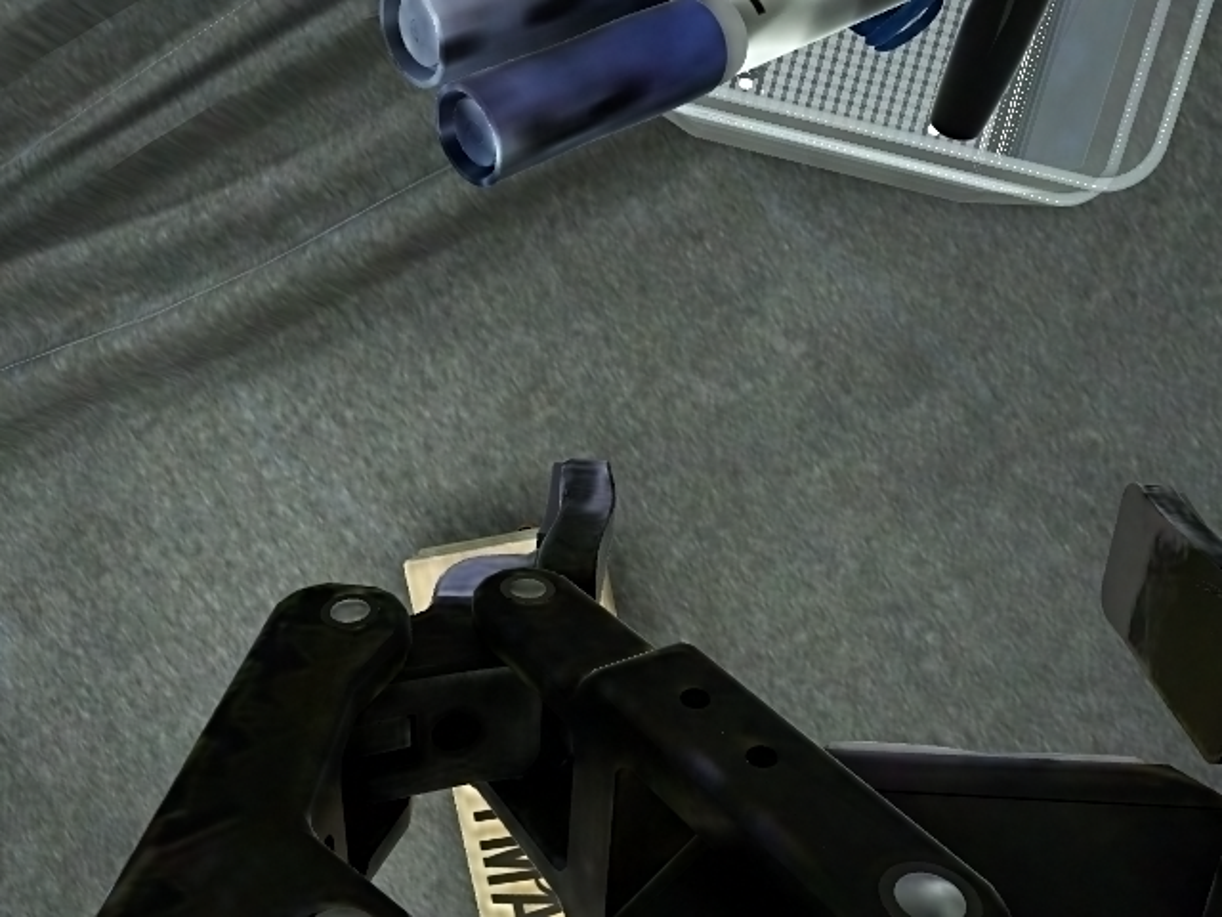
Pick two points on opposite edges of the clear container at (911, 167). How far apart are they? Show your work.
True size ≈ 8.6 cm
Edge pixels: (668, 118), (1072, 206)
Apparent size = sqrt((1072 - 668)^2 + (206 - 118)^2) = 413 px
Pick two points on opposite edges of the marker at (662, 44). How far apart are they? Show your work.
True size ≈ 1.6 cm
Edge pixels: (647, 7), (687, 103)
Apparent size = sqrt((687 - 647)^2 + (103 - 7)^2) = 104 px
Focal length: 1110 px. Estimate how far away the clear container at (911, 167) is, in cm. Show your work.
Distance from the camera = focal length * true size / apparent size = 1110 * 8.6 / 413 = 23.1 cm
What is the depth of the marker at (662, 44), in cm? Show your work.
Distance from the camera = focal length * true size / apparent size = 1110 * 1.6 / 104 = 17.1 cm
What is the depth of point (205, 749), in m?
0.09
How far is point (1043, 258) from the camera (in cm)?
29.3
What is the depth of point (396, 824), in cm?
11.9
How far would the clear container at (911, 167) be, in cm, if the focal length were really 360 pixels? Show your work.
Distance from the camera = focal length * true size / apparent size = 360 * 8.6 / 413 = 7.5 cm
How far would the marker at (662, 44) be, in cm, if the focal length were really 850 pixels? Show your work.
Distance from the camera = focal length * true size / apparent size = 850 * 1.6 / 104 = 13.1 cm
